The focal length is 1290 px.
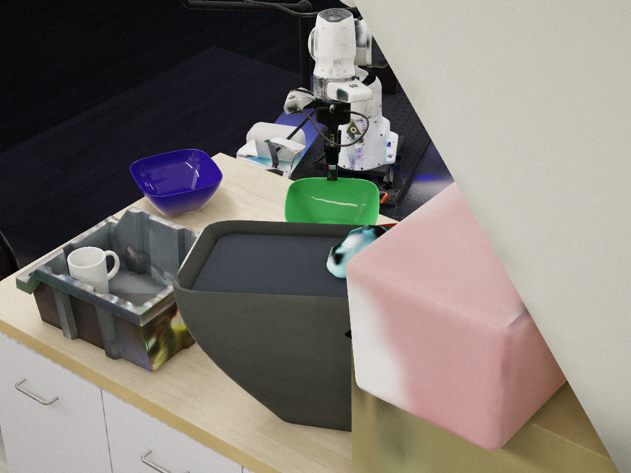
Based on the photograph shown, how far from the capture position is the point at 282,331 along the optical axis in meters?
2.265

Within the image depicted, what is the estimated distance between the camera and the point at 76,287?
2511mm

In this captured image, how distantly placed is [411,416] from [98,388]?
0.771 metres

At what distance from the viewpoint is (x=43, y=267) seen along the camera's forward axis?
256.7 centimetres

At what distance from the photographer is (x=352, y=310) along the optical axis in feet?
6.202

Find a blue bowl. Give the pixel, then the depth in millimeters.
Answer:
(163,173), 3129 millimeters

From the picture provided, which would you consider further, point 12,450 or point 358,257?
point 12,450

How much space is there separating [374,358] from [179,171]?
134.3 cm

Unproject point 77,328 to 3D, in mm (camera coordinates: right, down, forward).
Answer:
(-484, 187, 2628)

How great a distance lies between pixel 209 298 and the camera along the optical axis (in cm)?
226.2

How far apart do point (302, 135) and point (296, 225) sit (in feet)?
3.458

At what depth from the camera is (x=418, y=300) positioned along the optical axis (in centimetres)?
178.8

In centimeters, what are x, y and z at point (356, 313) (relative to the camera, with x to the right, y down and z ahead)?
(6.0, 11.3, 188.6)

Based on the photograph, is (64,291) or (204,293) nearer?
(204,293)

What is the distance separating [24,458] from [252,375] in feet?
2.786

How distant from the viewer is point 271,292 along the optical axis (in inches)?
90.09

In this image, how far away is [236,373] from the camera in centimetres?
233.7

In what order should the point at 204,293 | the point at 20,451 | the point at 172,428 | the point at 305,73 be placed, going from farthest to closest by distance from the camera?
the point at 305,73 → the point at 20,451 → the point at 172,428 → the point at 204,293
